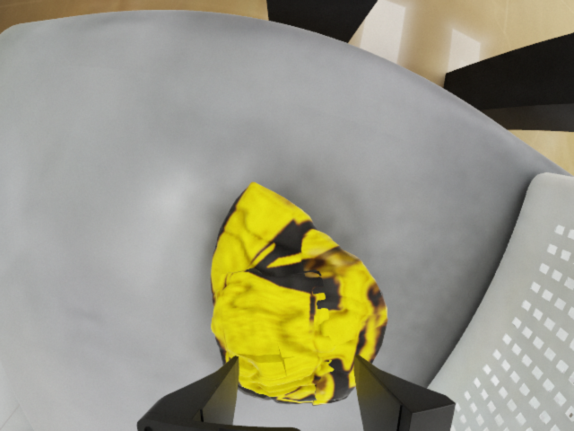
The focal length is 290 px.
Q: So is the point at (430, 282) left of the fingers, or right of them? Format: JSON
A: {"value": "right"}
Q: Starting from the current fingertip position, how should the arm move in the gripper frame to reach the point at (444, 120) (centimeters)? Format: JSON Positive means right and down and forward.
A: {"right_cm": 13, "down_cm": -18, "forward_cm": 3}
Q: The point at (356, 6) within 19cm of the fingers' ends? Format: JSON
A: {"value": false}
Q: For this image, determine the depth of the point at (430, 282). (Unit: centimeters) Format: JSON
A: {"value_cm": 25}
